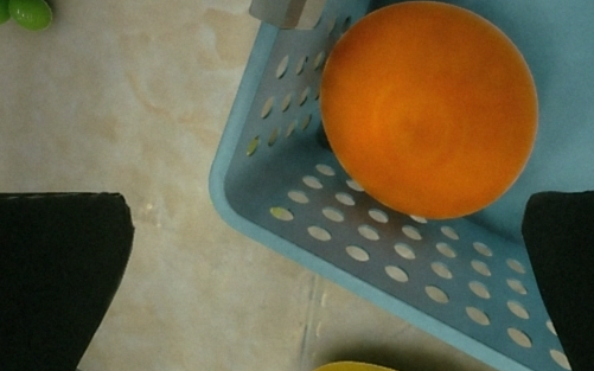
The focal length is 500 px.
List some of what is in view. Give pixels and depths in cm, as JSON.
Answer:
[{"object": "orange fruit", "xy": [409, 119], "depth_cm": 16.4}]

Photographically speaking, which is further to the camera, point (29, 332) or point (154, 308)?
point (154, 308)

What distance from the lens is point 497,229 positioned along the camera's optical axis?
22.5 cm

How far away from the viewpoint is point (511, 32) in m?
0.198

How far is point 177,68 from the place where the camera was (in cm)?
26.5

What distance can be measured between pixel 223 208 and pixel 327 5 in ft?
0.255

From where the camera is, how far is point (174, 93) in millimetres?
270

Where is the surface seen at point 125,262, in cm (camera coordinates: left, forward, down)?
(3.6, 11.4, 1.6)

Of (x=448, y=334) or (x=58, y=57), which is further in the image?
(x=58, y=57)

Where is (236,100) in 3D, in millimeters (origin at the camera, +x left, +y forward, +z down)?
(18, 158, -27)

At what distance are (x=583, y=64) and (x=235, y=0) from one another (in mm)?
160

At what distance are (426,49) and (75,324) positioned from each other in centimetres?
12.3

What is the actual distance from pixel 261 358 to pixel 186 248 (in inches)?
3.03

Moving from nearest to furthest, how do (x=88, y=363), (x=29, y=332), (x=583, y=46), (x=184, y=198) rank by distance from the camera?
(x=29, y=332)
(x=583, y=46)
(x=184, y=198)
(x=88, y=363)

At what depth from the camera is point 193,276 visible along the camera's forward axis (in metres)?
0.302

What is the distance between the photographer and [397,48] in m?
0.162

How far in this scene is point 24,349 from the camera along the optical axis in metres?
0.082

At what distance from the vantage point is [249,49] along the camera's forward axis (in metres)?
0.247
